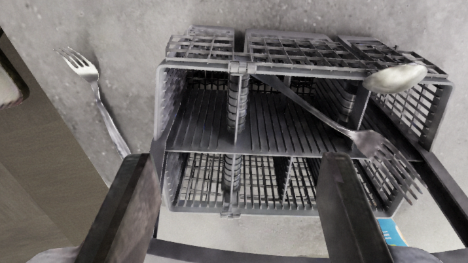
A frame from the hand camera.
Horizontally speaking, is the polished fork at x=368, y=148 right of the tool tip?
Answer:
yes
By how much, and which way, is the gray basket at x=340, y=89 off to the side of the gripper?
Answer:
right by 3.4 inches
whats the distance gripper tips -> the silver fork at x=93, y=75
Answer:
approximately 11.2 inches
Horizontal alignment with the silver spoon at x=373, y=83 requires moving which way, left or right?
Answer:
right
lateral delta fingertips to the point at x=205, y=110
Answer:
left by 1.5 inches
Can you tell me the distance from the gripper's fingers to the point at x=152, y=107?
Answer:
approximately 10.8 inches
